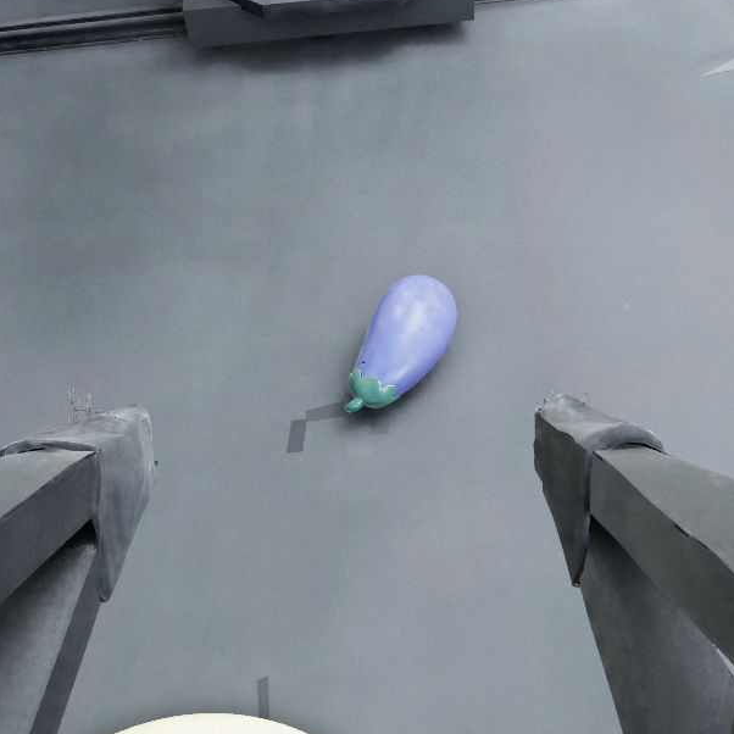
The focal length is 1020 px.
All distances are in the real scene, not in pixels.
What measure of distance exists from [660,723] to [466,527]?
32.1cm

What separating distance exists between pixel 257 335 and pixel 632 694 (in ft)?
1.340

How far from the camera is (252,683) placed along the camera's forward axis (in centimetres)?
41.1

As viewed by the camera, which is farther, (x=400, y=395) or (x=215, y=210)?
(x=215, y=210)

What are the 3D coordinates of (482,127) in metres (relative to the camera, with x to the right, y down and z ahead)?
(0.070, -0.145, 0.615)

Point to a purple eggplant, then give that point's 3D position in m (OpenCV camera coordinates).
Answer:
[416,322], at (0.023, -0.021, 0.475)

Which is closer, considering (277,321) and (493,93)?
(277,321)

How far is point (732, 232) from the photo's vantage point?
1.783 feet

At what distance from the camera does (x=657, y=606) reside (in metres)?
0.139

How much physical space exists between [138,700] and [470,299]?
251mm

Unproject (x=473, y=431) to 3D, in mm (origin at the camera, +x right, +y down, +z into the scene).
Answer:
(50, 30, 477)

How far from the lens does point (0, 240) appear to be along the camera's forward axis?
586 mm

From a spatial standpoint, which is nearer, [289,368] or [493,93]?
[289,368]

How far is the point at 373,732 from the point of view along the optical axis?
0.394 metres

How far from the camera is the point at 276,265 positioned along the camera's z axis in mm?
556

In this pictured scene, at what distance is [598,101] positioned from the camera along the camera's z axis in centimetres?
62.1

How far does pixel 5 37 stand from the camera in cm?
69.4

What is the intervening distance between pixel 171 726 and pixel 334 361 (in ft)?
0.633
